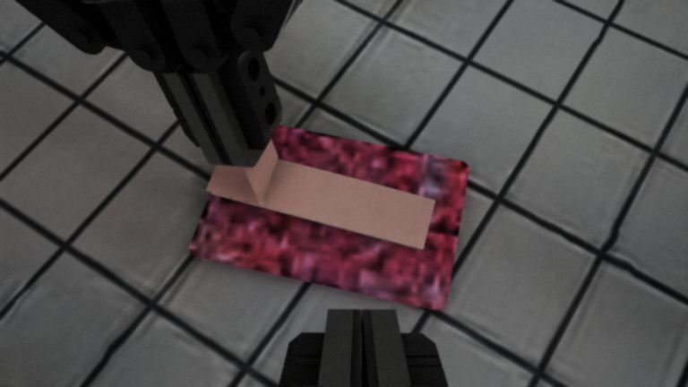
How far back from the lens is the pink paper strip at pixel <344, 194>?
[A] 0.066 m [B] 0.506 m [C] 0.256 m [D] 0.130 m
[C]
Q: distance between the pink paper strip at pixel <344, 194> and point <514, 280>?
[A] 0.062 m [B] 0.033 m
[A]
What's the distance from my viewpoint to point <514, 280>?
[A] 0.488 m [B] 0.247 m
[B]
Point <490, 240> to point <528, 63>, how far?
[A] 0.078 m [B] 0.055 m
[A]
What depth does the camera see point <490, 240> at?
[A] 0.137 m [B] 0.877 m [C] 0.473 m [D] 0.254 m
[D]
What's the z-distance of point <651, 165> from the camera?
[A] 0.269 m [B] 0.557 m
[A]
